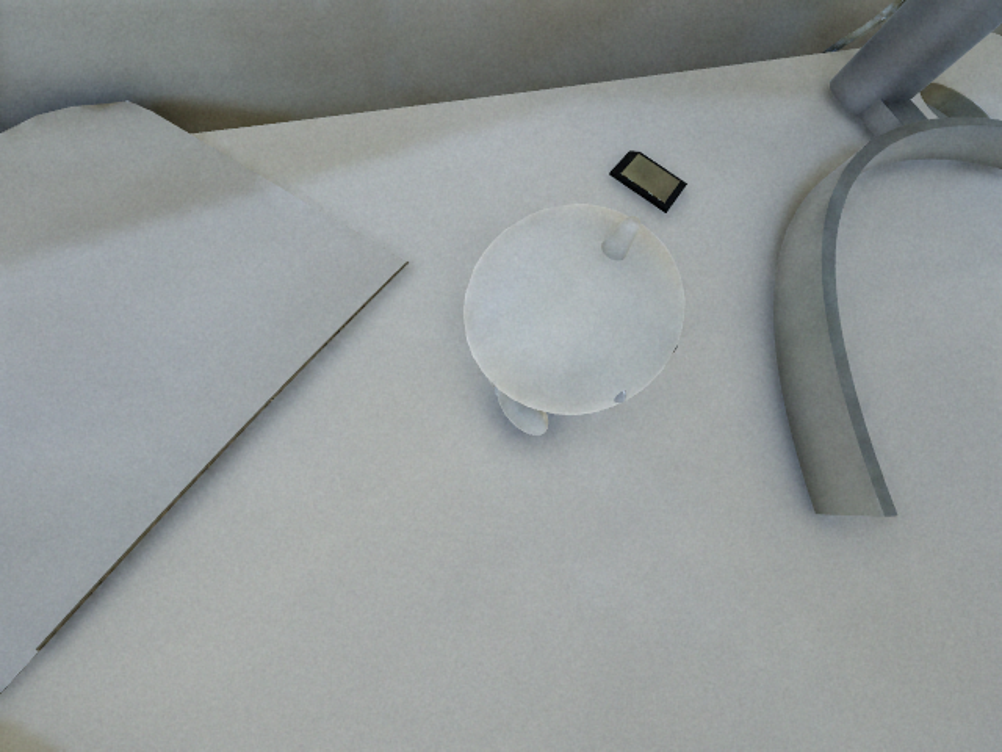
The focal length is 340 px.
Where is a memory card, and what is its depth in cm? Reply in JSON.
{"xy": [647, 184], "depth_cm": 15.7}
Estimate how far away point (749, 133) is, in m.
0.191
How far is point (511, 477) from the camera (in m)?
0.103
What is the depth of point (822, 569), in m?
0.110
